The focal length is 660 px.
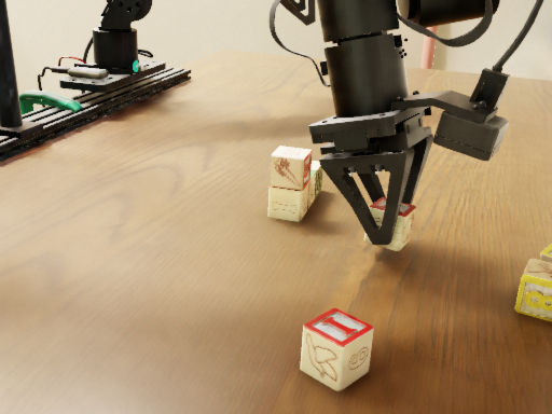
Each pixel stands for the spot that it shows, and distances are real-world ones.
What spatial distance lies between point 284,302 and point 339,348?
0.339ft

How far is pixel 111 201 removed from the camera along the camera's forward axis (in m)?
0.61

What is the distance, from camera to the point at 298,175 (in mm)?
568

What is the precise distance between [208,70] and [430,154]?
1.887 ft

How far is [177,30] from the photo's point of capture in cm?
172.7

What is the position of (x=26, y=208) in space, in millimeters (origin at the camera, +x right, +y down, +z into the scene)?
(-222, 1, 587)

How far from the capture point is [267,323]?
1.407ft

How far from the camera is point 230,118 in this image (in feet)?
3.02

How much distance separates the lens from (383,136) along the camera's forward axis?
17.96 inches

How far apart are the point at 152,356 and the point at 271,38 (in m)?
1.38

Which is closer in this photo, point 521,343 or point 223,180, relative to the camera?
point 521,343

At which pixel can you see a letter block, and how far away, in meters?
[408,214], 0.509 meters

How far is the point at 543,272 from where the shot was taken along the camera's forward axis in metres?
0.45

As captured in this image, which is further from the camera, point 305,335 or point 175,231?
point 175,231

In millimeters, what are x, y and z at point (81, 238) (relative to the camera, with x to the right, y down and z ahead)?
(-158, 26, 535)

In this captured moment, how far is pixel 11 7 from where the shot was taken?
72.07 inches

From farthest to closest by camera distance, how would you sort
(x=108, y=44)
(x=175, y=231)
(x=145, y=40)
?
(x=145, y=40) → (x=108, y=44) → (x=175, y=231)

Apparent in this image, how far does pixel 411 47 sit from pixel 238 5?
443 millimetres
